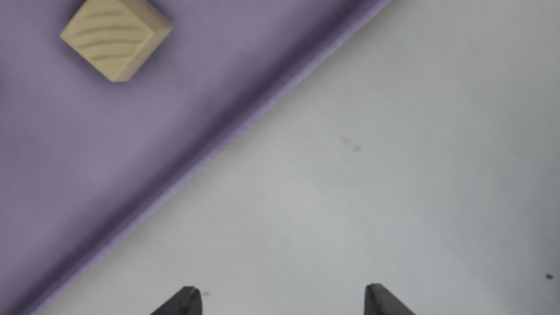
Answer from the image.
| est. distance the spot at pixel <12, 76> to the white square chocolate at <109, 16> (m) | 0.051 |
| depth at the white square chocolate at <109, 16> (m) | 0.194 |
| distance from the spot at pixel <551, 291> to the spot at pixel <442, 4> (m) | 0.120 |
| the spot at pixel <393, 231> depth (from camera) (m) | 0.235 |
